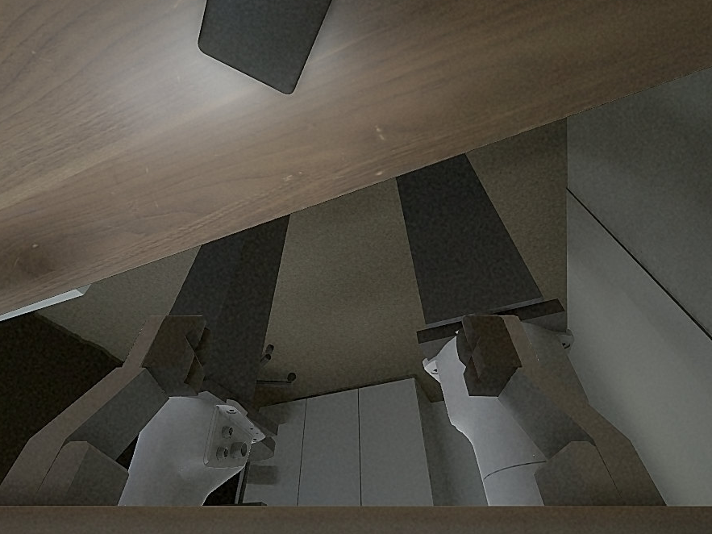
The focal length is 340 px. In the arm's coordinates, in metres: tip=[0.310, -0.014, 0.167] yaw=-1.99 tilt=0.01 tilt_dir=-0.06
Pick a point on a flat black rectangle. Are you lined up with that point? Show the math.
Flat black rectangle: pixel (262, 2)
Spot straight below the gripper: (341, 102)
Offset right in the picture ≈ -0.046 m
Offset up in the picture ≈ 0.062 m
Picture right, in the arm's axes = (cos(yaw), sin(yaw)) = (cos(-1.99), sin(-1.99)) = (-0.407, -0.913)
Picture up, in the arm's axes = (-sin(yaw), cos(yaw)) = (0.913, -0.407)
Move = offset right · picture right + offset up · picture up = -0.046 · (-0.407, -0.913) + 0.062 · (0.913, -0.407) = (0.075, 0.017) m
Target = tip + move = (0.310, -0.014) + (0.075, 0.017) = (0.385, 0.003) m
Length of the move = √(0.075² + 0.017²) = 0.077 m
Lined up (within 0.02 m)? 0.077 ≥ 0.02, so no
